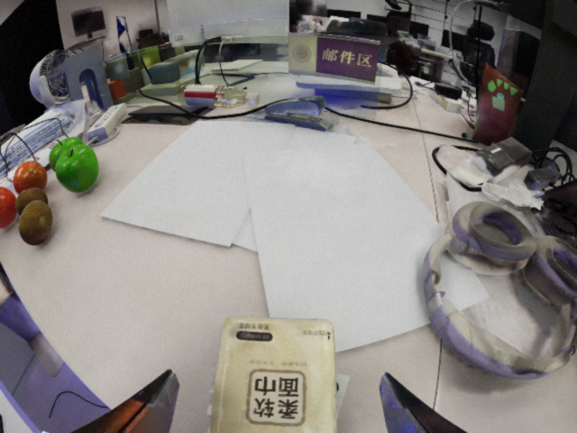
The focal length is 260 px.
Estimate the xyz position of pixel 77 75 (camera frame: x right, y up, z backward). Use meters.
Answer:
(-0.677, 0.452, -0.528)

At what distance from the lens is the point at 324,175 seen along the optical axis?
33.4cm

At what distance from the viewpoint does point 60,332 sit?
167mm

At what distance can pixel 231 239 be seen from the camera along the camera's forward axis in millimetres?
255

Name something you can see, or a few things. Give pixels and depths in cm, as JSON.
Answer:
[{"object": "black tablet-like panel", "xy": [155, 112], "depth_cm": 53.3}, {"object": "white paper sheet", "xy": [191, 205], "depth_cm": 29.5}, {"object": "plastic bottle", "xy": [229, 92], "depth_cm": 51.2}, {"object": "grey headphones", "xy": [490, 244], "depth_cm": 18.8}, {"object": "grey bookend", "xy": [81, 59], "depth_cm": 51.5}]

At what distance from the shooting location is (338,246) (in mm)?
247

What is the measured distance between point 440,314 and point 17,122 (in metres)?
1.826

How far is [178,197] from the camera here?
307 mm

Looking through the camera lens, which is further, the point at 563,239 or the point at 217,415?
the point at 563,239

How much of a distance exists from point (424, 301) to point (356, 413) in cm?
11.4

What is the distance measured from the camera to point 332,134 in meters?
0.428

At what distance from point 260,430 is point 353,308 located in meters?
0.142

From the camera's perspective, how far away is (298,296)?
20.8 cm

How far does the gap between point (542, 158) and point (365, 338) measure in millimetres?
556

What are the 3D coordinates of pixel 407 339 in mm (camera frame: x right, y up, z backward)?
(98, -101, -177)

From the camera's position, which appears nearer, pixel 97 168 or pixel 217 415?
pixel 217 415

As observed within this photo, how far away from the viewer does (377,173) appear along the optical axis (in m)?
0.339

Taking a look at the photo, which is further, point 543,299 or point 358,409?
point 543,299
